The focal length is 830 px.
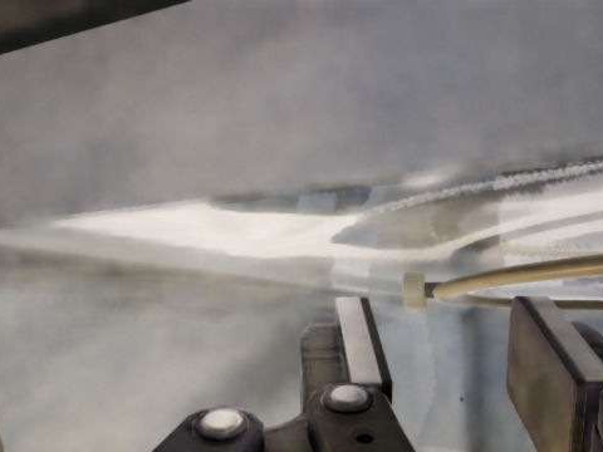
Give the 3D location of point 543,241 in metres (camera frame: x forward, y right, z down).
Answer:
(0.160, 0.046, 0.003)

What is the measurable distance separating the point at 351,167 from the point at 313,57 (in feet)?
0.047

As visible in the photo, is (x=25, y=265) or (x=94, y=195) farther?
(x=25, y=265)

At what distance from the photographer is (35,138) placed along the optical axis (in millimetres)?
119

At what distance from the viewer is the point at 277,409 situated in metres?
0.220

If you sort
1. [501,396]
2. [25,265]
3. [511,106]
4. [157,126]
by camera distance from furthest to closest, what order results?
[501,396]
[25,265]
[157,126]
[511,106]

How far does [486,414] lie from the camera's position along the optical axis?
34.9 cm

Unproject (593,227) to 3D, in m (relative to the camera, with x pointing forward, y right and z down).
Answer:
(0.142, 0.049, 0.000)

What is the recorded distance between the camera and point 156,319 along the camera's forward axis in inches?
7.11

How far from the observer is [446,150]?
0.287 ft

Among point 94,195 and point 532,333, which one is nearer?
point 94,195

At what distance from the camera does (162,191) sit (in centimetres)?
10.6

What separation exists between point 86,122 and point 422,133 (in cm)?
5.0

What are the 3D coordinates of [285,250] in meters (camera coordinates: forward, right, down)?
(0.160, -0.003, 0.005)

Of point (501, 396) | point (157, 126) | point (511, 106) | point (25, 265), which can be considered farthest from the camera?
point (501, 396)

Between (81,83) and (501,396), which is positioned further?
(501,396)

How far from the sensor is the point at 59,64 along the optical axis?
0.386ft

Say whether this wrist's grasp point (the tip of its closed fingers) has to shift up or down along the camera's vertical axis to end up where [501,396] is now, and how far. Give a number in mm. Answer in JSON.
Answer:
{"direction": "down", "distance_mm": 48}

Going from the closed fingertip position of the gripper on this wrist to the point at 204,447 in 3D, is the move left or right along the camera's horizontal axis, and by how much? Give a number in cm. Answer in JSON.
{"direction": "left", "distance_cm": 4.0}

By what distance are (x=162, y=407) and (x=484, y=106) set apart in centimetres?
11.8

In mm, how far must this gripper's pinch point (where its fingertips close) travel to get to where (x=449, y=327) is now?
176

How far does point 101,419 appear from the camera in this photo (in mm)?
163

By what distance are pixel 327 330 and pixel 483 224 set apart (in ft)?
0.121

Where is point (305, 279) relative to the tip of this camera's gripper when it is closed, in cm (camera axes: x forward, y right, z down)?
(5.2, -2.6, -0.9)

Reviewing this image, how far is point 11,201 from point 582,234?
0.097 metres

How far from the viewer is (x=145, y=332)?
0.581ft
